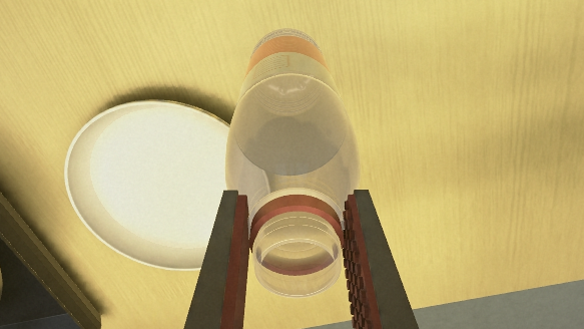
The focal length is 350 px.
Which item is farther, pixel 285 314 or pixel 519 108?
pixel 285 314

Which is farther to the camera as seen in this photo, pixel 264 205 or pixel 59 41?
pixel 59 41

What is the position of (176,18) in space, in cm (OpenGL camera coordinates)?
(-10.1, 12.8, -30.3)

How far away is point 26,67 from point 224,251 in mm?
344

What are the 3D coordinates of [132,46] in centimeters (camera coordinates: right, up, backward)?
(-14.6, 10.8, -31.4)

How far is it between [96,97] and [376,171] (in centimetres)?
29.7

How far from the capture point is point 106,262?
1.469 feet

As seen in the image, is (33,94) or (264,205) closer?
(264,205)

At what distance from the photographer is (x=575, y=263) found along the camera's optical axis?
45.7 cm

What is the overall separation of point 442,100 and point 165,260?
1.165 ft

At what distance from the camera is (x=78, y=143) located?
0.334m

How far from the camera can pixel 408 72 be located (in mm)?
330

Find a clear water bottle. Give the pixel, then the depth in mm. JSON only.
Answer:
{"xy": [289, 179], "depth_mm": 115}

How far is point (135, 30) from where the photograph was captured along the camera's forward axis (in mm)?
307

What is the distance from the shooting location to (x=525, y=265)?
45.8 cm

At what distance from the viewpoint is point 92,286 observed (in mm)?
470

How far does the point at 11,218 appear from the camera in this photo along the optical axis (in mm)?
377

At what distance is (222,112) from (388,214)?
224mm
